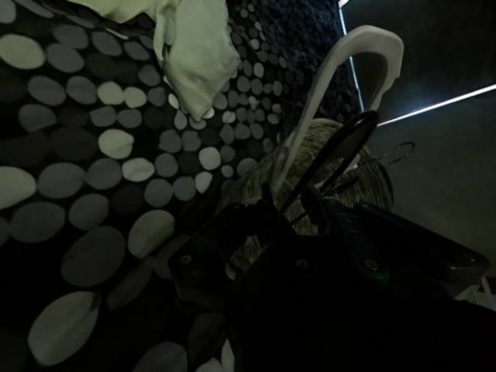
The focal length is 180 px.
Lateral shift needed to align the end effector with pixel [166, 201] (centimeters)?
18.8 centimeters to the left, more or less.
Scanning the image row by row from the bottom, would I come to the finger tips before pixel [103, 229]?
No.
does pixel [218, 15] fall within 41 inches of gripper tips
Yes.
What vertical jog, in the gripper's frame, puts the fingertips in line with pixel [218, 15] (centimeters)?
It's 24.2 centimeters up in the gripper's frame.
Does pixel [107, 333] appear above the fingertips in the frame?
No.
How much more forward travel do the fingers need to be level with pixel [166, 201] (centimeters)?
I'd say 15.8 centimeters.
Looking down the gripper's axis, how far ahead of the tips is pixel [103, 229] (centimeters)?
About 8.6 centimeters, forward only.
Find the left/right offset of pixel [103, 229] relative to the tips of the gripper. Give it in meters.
Close to 0.261 meters to the left.
